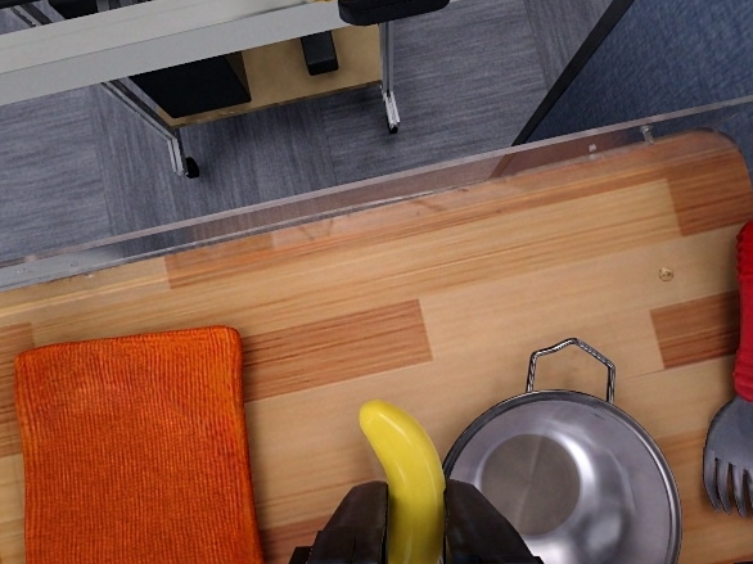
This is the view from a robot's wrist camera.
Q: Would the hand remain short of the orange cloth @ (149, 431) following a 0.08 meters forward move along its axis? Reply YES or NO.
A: NO
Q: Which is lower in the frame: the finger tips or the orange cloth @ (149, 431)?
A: the finger tips
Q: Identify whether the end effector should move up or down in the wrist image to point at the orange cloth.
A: up
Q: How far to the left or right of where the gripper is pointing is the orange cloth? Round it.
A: 0.12 meters to the left
